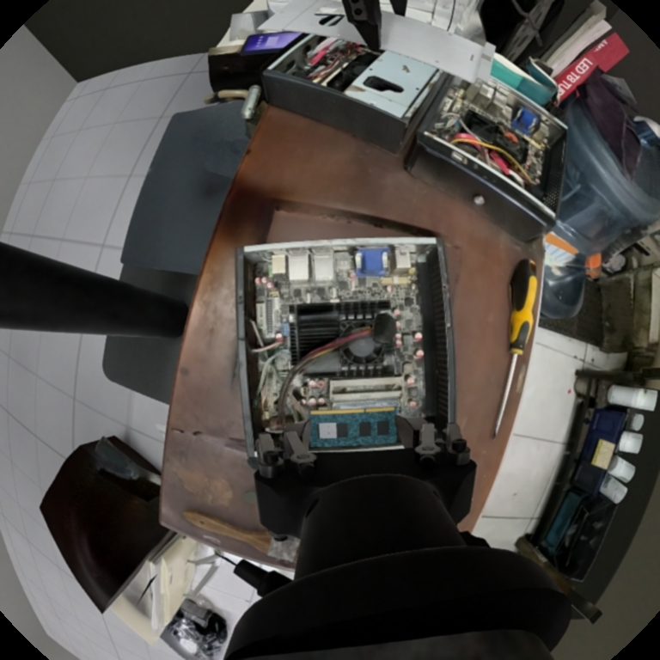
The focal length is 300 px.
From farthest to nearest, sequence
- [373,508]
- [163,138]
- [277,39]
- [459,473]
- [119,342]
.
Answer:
[119,342], [163,138], [277,39], [459,473], [373,508]

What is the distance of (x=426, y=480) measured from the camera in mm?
97

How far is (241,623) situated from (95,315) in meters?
0.604

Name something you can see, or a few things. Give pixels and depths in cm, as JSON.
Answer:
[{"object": "blue crate", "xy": [610, 424], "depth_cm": 83.1}, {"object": "teal memory board", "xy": [346, 424], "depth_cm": 21.9}, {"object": "dark purple cloth", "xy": [603, 131], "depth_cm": 25.4}]

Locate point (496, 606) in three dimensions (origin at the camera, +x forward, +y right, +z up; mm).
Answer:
(24, 23, -38)

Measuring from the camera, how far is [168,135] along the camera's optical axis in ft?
1.855

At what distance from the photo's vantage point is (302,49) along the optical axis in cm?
28.8

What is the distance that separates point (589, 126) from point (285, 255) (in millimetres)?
551

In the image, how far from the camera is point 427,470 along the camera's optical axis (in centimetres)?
10.5

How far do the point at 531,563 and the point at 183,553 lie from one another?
126.1 centimetres

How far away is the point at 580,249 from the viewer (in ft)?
1.522

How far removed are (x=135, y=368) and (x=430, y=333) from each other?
94.9cm

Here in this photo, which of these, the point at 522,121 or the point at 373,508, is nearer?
the point at 373,508

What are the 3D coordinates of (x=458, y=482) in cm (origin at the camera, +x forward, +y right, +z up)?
(9.6, 4.9, -5.8)

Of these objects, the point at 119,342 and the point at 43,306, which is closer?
the point at 43,306

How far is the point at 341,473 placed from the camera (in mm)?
110

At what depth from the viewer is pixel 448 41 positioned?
15.0 centimetres

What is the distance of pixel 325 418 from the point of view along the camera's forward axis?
22.0cm
